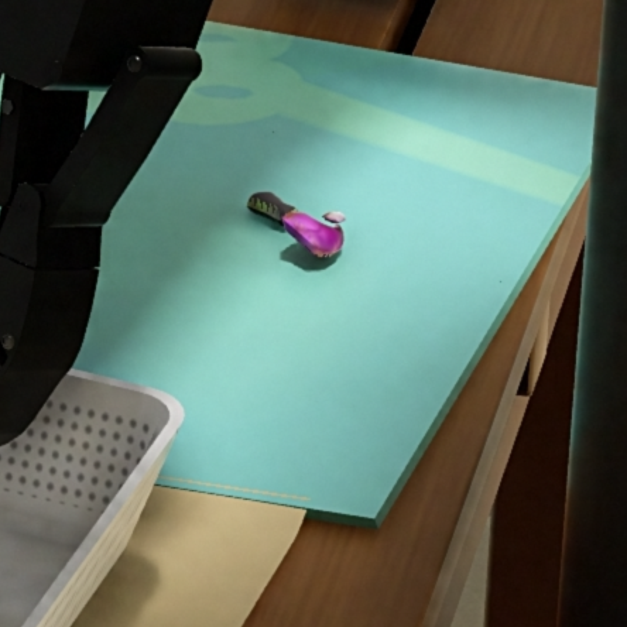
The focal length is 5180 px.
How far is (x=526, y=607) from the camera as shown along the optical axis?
77.38 inches

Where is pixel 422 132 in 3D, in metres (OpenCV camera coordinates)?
(0.034, -0.056, 1.618)

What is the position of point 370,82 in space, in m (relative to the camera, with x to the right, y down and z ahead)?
(0.018, -0.073, 1.647)

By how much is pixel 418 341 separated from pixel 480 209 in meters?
0.085

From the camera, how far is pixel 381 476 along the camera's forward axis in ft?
4.706

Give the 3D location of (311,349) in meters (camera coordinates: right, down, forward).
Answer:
(-0.001, 0.010, 1.495)

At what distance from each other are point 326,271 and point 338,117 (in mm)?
101

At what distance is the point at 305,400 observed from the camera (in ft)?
4.821

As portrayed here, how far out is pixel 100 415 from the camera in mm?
1390

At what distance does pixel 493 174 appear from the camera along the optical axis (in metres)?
1.595

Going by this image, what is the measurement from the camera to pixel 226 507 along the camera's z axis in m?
1.418

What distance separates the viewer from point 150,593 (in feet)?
4.530

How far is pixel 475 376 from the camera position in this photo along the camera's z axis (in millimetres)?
1493

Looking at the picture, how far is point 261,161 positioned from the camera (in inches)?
62.85
